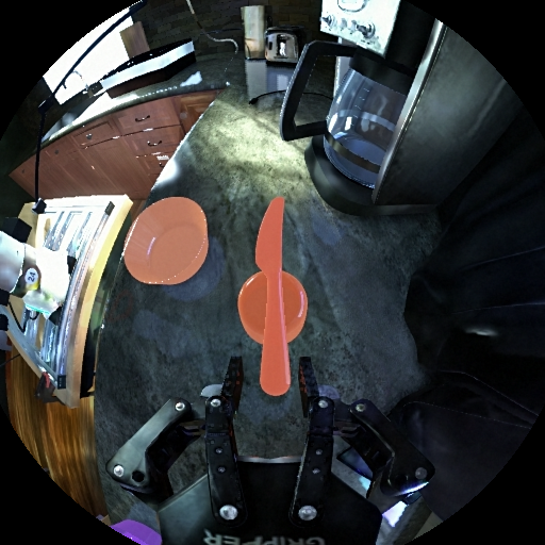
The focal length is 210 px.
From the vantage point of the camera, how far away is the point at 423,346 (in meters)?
0.215

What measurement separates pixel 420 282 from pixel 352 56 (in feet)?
0.988

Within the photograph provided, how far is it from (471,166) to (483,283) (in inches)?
6.44

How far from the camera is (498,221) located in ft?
0.570

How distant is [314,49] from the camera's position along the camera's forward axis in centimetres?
13.0

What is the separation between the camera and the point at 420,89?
0.295ft

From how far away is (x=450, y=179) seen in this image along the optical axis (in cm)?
19.9

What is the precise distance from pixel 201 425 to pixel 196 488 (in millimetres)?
39

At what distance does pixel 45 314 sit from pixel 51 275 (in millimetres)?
135

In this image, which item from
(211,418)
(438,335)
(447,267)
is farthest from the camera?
(447,267)

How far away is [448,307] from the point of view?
21.4cm

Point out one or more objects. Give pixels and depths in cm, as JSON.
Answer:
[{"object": "orange knife", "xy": [275, 330], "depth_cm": 14.9}, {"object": "glass coffee pot", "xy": [366, 129], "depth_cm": 18.2}, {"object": "toaster", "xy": [280, 44], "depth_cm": 43.3}, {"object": "orange cup", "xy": [248, 300], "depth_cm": 16.4}, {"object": "upright cylinder", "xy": [257, 40], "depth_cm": 47.9}, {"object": "orange bowl", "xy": [166, 240], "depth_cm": 27.5}]

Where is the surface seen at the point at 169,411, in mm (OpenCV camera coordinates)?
(-51, 68, 78)

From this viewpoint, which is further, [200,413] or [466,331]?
[466,331]

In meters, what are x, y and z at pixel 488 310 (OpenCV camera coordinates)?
(0.321, 0.056, 0.187)

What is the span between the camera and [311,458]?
0.183 feet

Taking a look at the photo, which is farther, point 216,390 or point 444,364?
point 444,364

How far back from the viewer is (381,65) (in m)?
0.110
